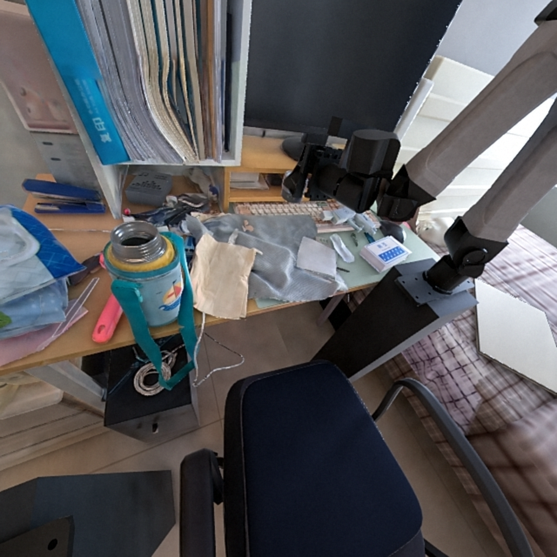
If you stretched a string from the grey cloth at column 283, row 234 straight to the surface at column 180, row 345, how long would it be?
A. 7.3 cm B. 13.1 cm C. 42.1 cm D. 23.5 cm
C. 42.1 cm
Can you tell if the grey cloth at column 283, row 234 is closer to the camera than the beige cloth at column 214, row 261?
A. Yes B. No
B. No
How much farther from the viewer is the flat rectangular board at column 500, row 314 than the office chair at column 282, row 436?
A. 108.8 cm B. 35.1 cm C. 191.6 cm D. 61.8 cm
B. 35.1 cm
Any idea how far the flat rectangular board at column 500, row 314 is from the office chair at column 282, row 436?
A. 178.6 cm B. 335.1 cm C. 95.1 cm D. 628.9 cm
C. 95.1 cm
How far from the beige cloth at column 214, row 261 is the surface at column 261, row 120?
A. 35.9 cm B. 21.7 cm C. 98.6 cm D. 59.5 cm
A. 35.9 cm
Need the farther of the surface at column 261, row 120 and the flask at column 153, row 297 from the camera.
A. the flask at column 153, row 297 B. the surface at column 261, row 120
B. the surface at column 261, row 120
